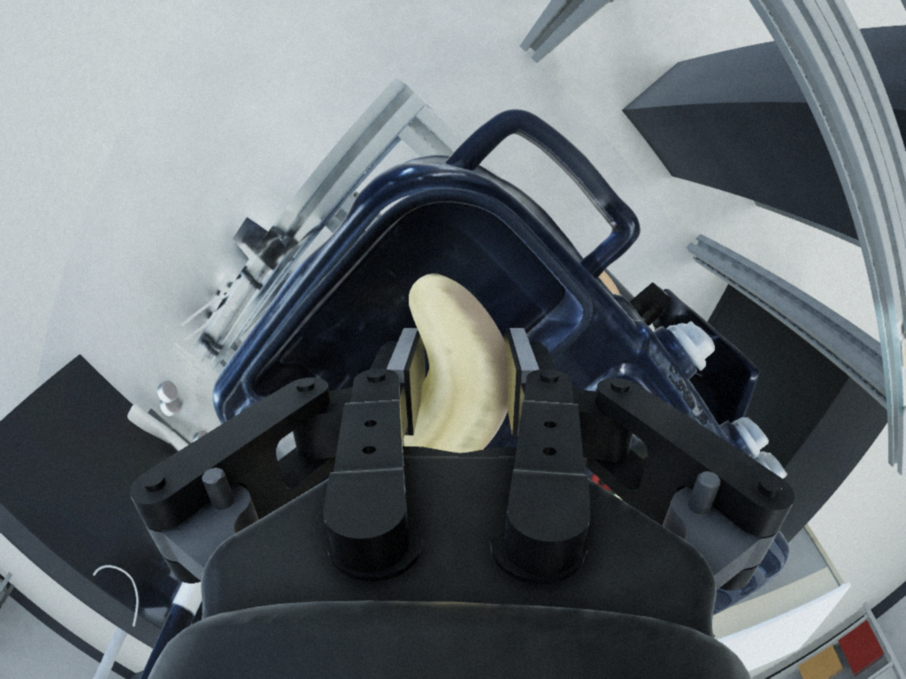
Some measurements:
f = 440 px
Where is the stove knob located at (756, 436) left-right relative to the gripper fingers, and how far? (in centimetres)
right: 17.9
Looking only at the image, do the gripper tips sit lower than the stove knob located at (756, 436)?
no
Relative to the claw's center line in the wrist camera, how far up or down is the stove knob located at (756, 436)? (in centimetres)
down: 7.2
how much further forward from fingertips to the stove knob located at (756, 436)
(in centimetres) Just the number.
4.7
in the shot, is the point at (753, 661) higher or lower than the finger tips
lower
